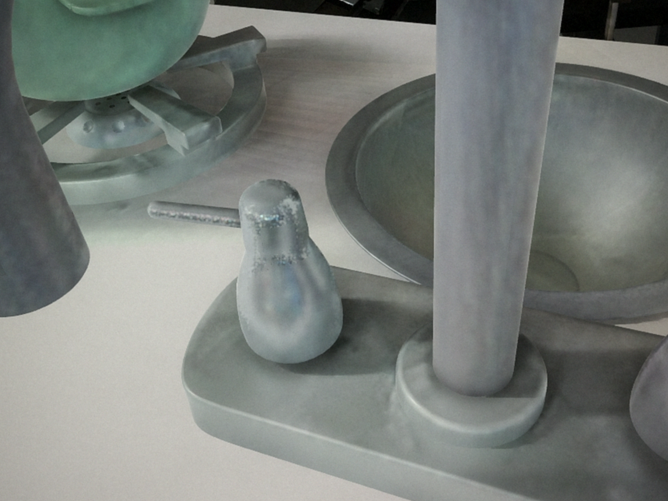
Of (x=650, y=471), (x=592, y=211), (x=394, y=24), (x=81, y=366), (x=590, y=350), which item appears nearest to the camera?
(x=650, y=471)

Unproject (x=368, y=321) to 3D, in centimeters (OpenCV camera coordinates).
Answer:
(1.0, 2.0, 19.0)

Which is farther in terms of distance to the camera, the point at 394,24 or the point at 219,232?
the point at 394,24

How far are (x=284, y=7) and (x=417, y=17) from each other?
0.512 ft

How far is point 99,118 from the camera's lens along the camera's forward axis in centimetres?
29.6

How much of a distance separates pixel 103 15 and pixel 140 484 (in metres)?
0.158

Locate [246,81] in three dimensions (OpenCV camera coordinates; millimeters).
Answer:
(-40, -77, 310)

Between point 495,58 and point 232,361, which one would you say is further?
point 232,361

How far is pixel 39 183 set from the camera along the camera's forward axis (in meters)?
0.094

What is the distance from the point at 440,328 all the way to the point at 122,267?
0.131 m

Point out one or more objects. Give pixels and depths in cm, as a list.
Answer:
- tap knob (296, 308): 16.5 cm
- tap spout (478, 182): 12.0 cm

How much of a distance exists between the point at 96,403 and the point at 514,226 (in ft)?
0.434

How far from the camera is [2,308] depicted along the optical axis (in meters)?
0.099

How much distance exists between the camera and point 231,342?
0.189 meters

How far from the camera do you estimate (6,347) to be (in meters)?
0.215

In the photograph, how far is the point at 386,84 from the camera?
1.047 ft

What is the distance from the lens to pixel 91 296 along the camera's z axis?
229 mm

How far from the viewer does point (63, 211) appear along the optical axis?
100 millimetres
